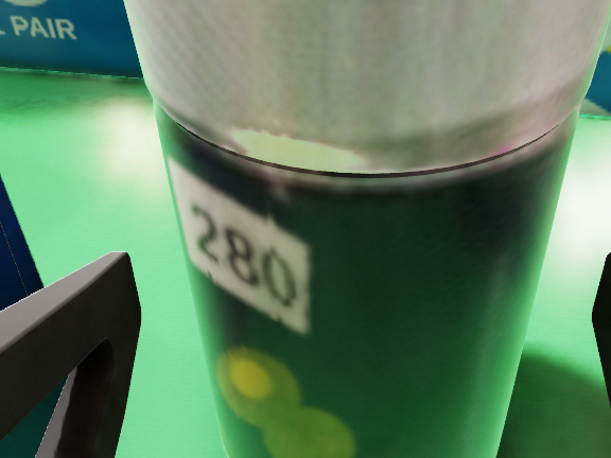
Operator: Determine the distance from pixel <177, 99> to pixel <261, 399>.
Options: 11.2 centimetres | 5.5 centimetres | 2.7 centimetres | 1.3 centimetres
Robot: 5.5 centimetres
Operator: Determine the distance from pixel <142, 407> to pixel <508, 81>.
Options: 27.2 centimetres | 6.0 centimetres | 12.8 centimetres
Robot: 12.8 centimetres
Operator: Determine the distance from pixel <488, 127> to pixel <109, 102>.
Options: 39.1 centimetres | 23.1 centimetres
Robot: 23.1 centimetres
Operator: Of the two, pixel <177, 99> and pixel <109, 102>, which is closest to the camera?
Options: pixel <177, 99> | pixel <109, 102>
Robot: pixel <177, 99>
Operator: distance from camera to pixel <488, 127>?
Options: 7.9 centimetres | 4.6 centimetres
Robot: 7.9 centimetres
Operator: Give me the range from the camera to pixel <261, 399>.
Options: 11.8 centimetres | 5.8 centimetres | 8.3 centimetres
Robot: 11.8 centimetres
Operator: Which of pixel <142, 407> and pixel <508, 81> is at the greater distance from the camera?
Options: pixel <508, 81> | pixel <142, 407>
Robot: pixel <142, 407>
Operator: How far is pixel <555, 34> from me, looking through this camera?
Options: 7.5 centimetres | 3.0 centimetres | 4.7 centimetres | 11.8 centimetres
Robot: 7.5 centimetres
